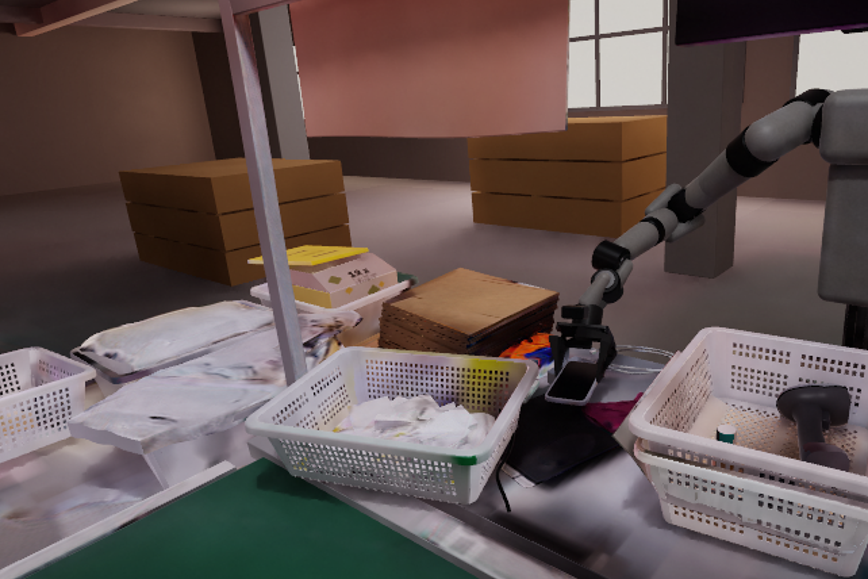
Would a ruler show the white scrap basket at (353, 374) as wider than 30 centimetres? yes
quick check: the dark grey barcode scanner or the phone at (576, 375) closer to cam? In this photo, of the dark grey barcode scanner and the phone at (576, 375), the one closer to the camera is the dark grey barcode scanner.
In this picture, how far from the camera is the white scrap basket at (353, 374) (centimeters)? From the viewpoint of this photo, the white scrap basket at (353, 374) is 118.0 centimetres away.
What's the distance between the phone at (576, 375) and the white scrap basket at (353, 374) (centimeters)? The 3D distance between the phone at (576, 375) and the white scrap basket at (353, 374) comes to 42.8 centimetres.
